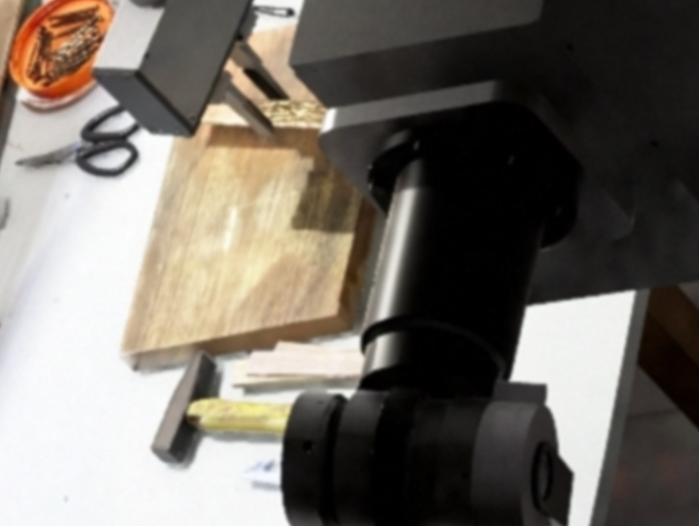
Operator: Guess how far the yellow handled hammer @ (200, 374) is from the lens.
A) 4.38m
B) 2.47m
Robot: A) 4.38m
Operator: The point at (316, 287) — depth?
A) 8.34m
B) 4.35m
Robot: B) 4.35m
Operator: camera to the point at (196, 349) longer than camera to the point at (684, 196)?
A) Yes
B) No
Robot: A) Yes
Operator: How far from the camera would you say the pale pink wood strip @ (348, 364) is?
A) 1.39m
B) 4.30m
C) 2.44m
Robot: B) 4.30m
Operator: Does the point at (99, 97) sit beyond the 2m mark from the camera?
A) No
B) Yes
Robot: B) Yes
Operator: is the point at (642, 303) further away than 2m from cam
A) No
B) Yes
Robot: B) Yes
